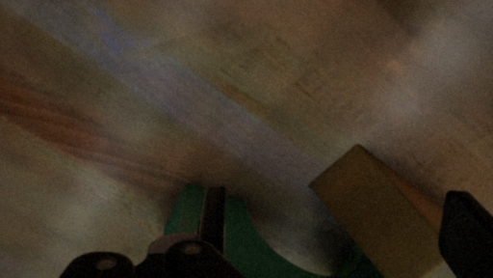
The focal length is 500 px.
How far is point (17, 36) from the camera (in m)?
0.227
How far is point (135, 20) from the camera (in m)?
0.225
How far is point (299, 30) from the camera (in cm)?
23.1
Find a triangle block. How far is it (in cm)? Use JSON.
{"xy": [395, 243], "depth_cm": 25.9}
